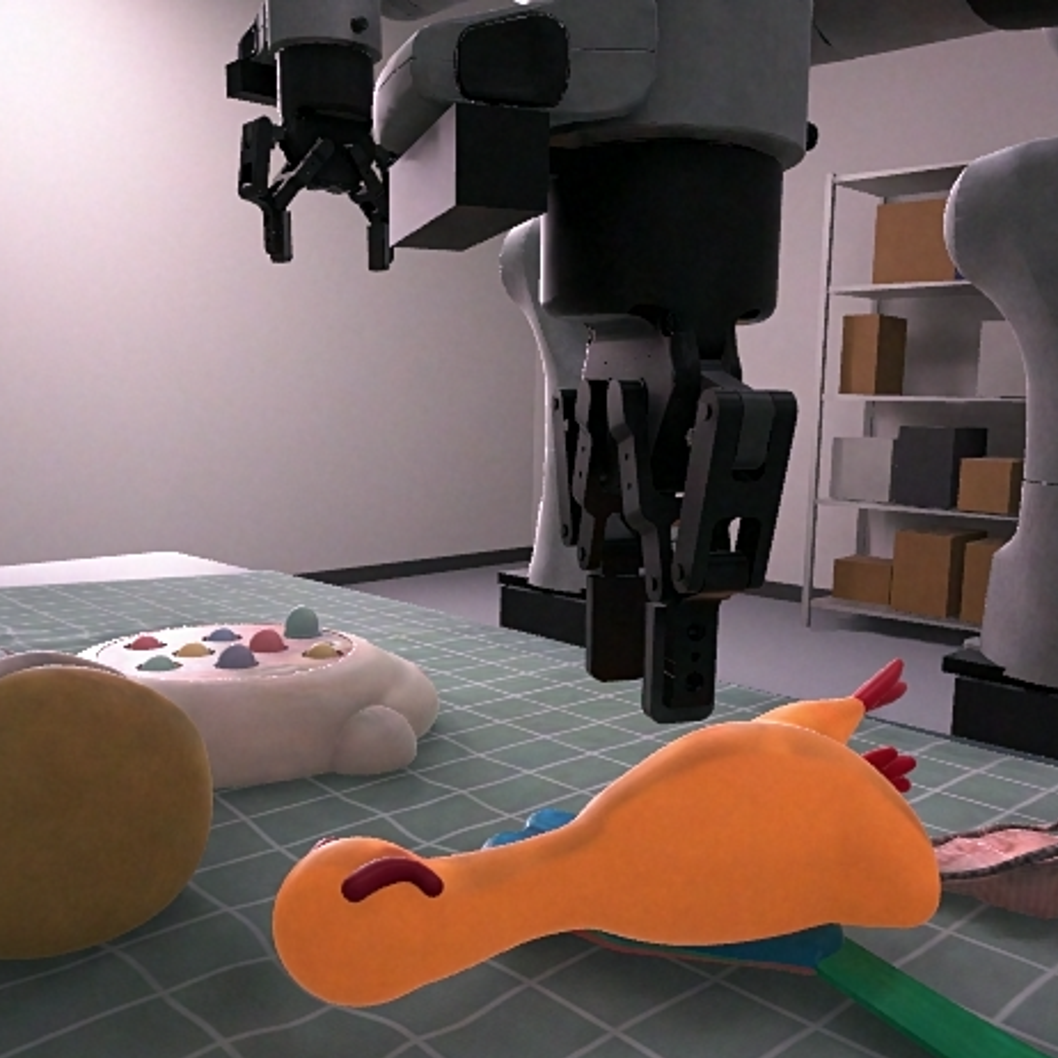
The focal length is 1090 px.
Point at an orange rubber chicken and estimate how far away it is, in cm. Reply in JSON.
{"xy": [784, 859], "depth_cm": 34.2}
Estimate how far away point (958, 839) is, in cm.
47.6
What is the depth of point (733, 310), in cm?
31.6
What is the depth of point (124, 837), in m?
0.369
